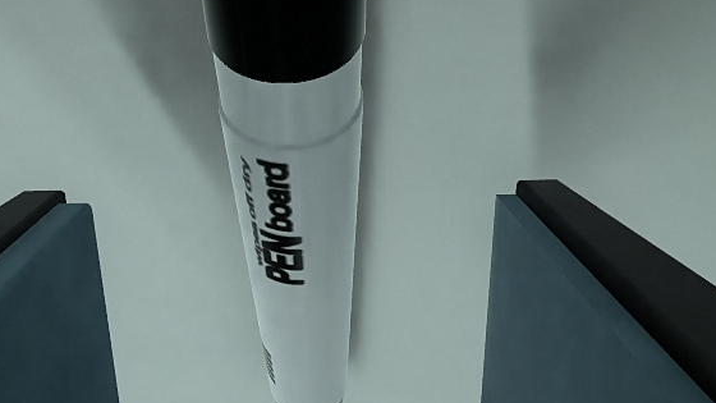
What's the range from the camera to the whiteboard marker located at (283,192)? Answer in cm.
7.5
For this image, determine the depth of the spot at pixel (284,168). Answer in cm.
7.2
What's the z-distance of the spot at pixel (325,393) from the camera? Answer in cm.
12.7
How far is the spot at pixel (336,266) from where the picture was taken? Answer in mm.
92
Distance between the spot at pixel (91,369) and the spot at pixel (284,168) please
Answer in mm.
28
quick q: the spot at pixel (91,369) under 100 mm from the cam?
yes
